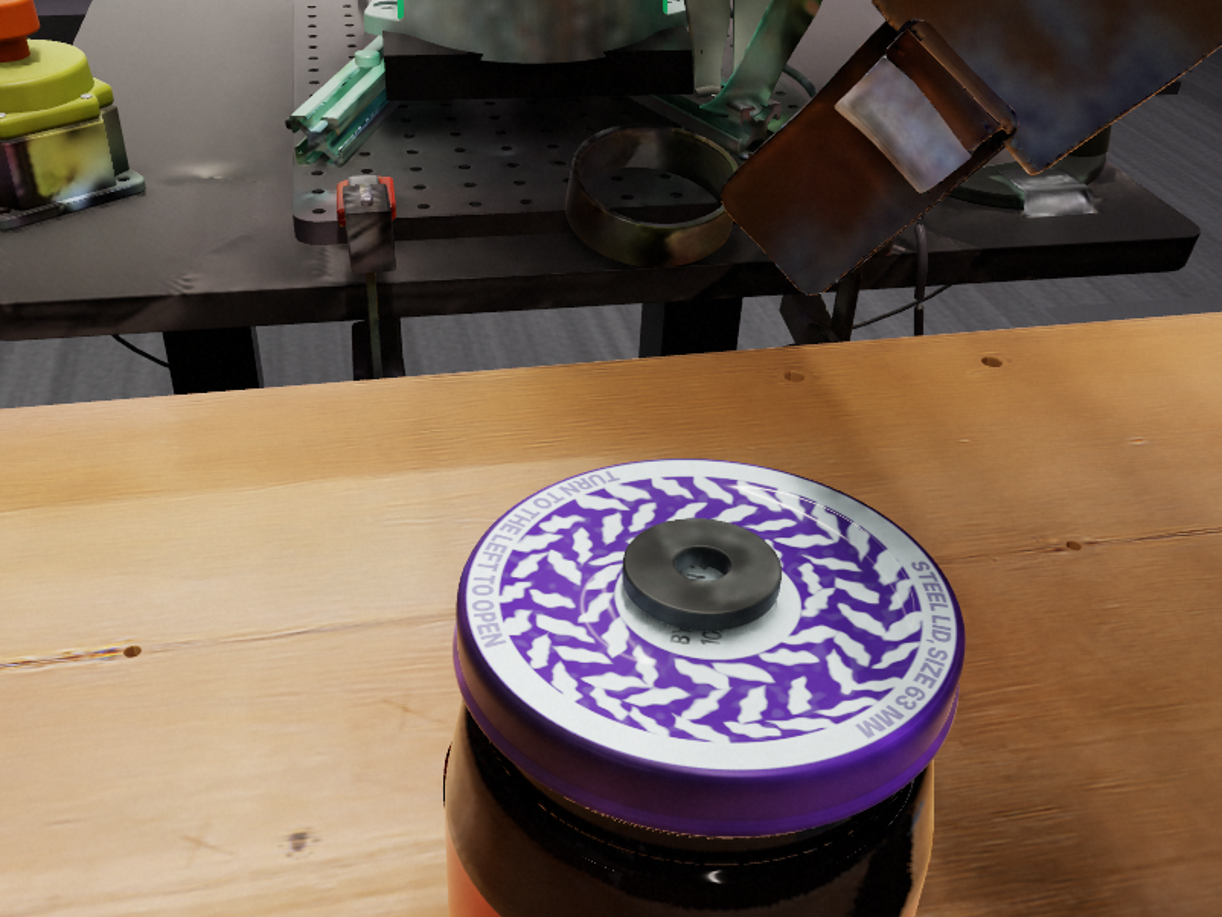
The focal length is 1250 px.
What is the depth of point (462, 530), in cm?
39.4
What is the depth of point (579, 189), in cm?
58.4
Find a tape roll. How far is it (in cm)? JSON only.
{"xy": [590, 221], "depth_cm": 58.5}
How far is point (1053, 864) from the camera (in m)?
0.293
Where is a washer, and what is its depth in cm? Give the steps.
Location: (745, 585)
Edge pixels: (622, 574), (781, 574)
Apparent size = 781 - 622 = 159 px
Real size ≈ 2.0 cm
Distance from the camera = focal length · real size / apparent size = 1250 · 2.0 / 159 = 15.7 cm
